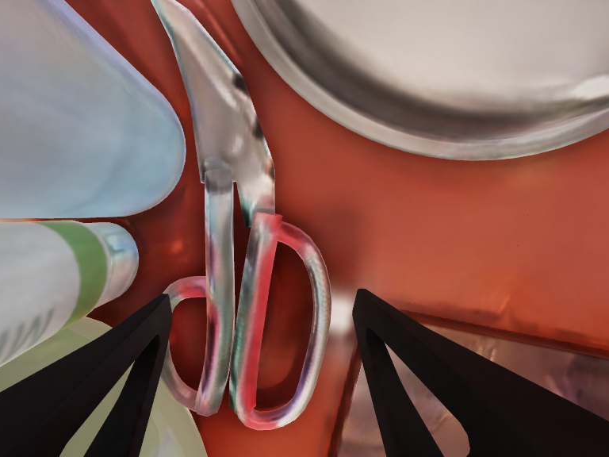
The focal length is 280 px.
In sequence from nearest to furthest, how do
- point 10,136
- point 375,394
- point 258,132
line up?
point 10,136 < point 375,394 < point 258,132

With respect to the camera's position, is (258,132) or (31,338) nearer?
(31,338)

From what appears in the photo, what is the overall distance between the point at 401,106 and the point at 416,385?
5.03 inches

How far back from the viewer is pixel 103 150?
0.239 feet

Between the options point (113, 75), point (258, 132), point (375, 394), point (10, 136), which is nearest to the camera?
point (10, 136)

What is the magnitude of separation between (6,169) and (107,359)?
0.153 ft

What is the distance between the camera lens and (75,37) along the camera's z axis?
60 millimetres

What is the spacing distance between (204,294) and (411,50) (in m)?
0.13

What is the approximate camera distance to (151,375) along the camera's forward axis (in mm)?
89

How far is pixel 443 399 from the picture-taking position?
67 mm

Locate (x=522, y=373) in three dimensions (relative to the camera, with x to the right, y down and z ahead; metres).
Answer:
(0.102, 0.069, 0.147)

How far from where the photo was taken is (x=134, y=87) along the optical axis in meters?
0.09

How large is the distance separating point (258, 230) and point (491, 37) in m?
0.11

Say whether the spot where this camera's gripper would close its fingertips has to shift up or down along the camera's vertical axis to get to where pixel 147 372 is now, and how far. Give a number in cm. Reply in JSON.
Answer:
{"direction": "down", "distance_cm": 1.7}

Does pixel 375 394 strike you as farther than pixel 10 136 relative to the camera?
Yes

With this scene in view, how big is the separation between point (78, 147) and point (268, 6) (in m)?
0.10

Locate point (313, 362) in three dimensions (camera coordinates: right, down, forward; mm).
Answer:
(3, 62, 132)

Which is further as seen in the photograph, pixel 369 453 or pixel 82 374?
pixel 369 453

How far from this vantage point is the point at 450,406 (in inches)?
2.56

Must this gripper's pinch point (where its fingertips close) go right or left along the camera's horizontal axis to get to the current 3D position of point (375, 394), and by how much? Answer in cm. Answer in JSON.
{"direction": "right", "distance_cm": 4.0}

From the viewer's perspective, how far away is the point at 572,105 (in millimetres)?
121

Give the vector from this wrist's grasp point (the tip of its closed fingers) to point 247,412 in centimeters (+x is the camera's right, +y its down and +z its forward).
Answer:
(-1.0, 5.5, 1.6)

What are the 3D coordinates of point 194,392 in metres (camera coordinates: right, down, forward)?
(-0.055, 0.081, 0.134)

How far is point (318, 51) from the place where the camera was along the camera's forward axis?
114 mm

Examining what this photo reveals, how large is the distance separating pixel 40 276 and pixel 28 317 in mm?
12

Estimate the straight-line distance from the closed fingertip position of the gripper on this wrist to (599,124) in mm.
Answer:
174

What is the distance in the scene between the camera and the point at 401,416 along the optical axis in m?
0.09
